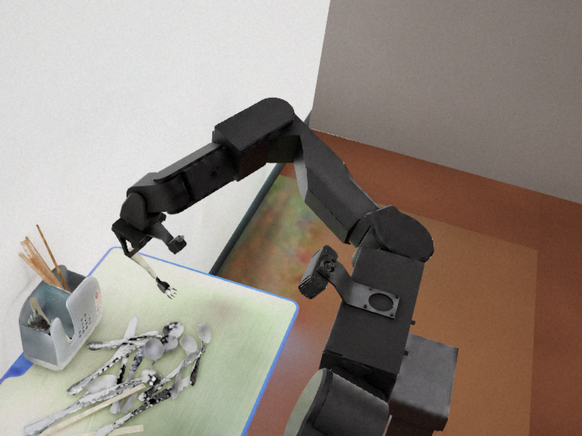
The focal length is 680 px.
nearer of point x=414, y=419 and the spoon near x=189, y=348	point x=414, y=419
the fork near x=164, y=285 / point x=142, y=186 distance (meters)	0.27
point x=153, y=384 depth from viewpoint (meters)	1.36
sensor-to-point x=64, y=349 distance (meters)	1.33
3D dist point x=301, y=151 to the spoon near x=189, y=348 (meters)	0.49
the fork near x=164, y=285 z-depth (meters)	1.44
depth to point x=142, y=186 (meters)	1.27
